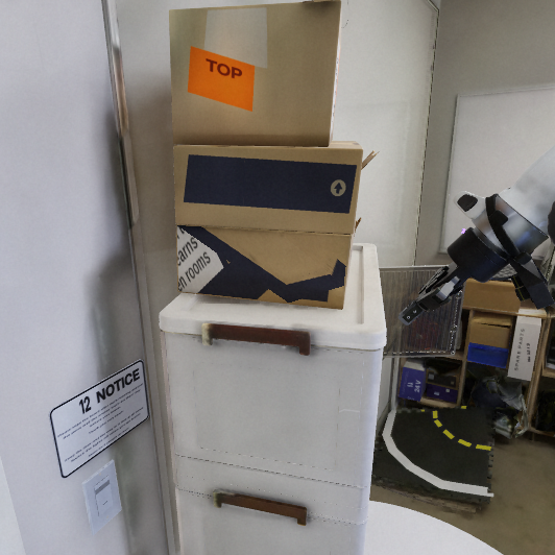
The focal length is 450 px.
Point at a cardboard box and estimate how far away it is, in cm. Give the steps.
Position in the image: (250, 75)
Opposite edges: (171, 73), (337, 73)
Size in pixels = 337 - 171 = 166 px
True size ≈ 21.5 cm
Depth = focal length * true size / size in pixels = 450 * 21.5 / 166 = 58.3 cm
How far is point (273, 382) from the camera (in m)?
0.57
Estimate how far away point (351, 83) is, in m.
1.51
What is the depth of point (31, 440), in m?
0.66
